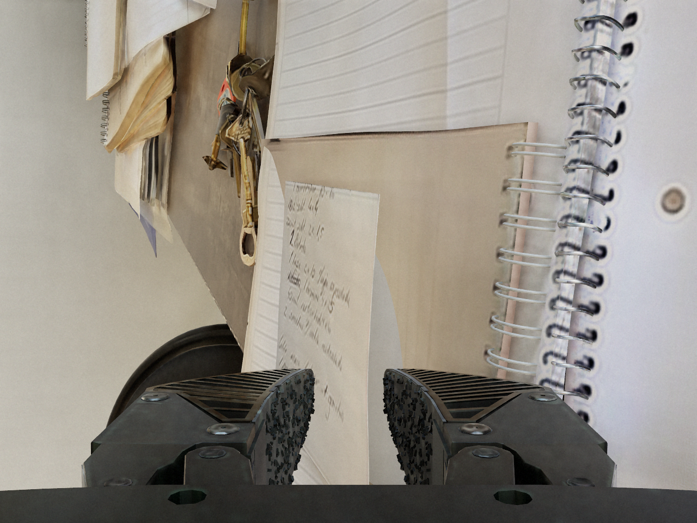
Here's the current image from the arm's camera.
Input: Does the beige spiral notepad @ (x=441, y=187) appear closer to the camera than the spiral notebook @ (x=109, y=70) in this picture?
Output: yes
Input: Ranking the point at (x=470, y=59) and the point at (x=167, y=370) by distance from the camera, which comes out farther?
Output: the point at (x=167, y=370)
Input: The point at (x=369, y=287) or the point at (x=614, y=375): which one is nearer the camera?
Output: the point at (x=614, y=375)
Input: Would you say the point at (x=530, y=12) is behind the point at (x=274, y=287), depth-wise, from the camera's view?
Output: no
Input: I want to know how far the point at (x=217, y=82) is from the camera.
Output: 20.5 in
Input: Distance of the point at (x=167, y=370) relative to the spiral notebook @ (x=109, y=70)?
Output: 11.7 in
